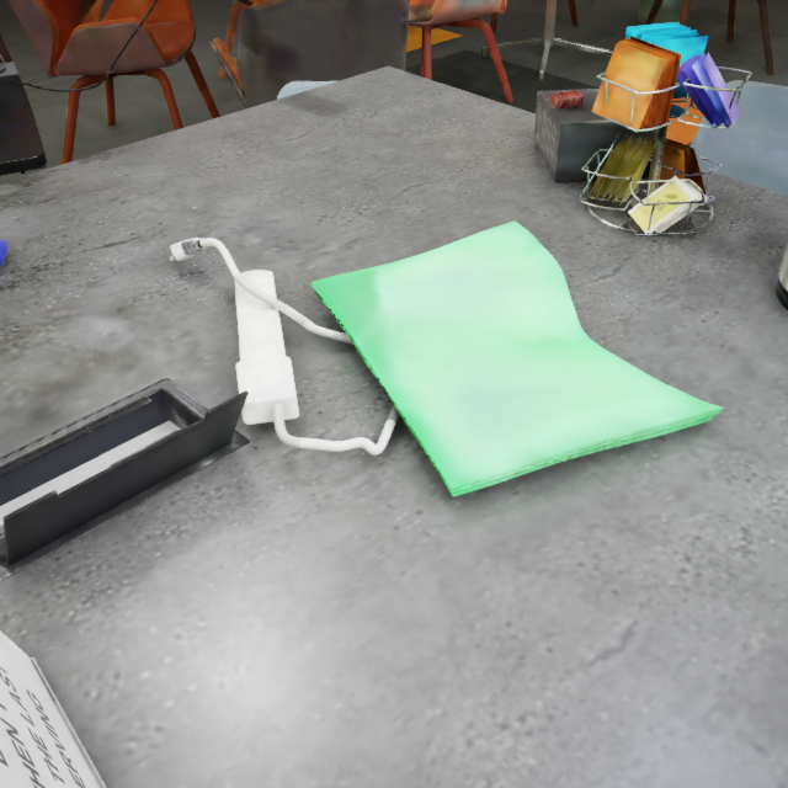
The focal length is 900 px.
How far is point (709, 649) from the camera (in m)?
0.598
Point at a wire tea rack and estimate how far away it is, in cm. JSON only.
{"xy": [653, 182], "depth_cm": 110.2}
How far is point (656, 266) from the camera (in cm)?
101.2
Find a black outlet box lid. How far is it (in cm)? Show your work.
Location: (140, 466)
Opposite edges: (5, 542), (242, 411)
Size in pixels = √((242 − 5)² + (542 − 411)²) = 271 px
Real size ≈ 20.0 cm
Distance from the camera = focal length × real size ÷ size in pixels = 900 × 20.0 ÷ 271 = 66.4 cm
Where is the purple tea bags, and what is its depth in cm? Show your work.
Location: (701, 65)
Opposite edges: (693, 102), (725, 83)
Size in pixels = √((725 − 693)² + (102 − 83)²) = 37 px
Real size ≈ 4.4 cm
Distance from the camera = focal length × real size ÷ size in pixels = 900 × 4.4 ÷ 37 = 107.0 cm
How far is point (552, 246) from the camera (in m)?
1.053
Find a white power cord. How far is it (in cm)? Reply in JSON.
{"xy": [185, 254], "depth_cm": 99.1}
